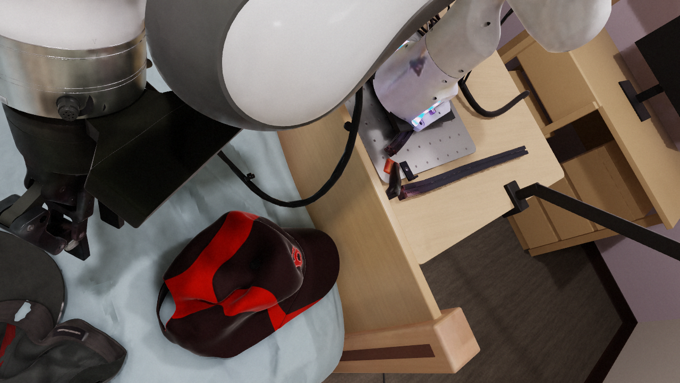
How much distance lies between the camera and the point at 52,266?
454 mm

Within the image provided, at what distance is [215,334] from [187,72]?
39.6cm

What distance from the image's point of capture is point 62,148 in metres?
0.242

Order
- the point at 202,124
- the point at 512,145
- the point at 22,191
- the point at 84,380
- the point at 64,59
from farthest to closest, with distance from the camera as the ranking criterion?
the point at 512,145
the point at 22,191
the point at 84,380
the point at 202,124
the point at 64,59

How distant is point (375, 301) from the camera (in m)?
0.616

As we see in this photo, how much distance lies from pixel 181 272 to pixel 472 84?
3.137 ft

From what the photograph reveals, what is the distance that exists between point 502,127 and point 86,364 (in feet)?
3.557

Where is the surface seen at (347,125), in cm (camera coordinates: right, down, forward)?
(0.8, -6.5, 38.2)

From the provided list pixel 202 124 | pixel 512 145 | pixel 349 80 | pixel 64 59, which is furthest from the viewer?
pixel 512 145

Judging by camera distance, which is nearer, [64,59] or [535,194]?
[64,59]

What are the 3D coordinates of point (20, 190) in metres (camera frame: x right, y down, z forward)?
(-0.390, -0.002, 0.469)

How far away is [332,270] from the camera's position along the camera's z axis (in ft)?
2.066

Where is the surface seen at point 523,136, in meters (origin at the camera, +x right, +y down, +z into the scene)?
(0.555, -0.166, 1.161)

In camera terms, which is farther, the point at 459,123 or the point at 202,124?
the point at 459,123

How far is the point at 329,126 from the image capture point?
0.604 metres

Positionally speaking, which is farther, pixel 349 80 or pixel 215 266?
pixel 215 266

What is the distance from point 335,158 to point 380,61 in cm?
43.2

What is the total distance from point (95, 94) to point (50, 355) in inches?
14.51

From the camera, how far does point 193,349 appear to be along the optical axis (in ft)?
1.557

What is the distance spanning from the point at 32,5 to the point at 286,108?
0.130 m

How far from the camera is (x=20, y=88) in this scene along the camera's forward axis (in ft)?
0.666

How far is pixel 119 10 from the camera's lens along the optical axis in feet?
0.662

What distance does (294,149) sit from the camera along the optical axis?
2.271 feet
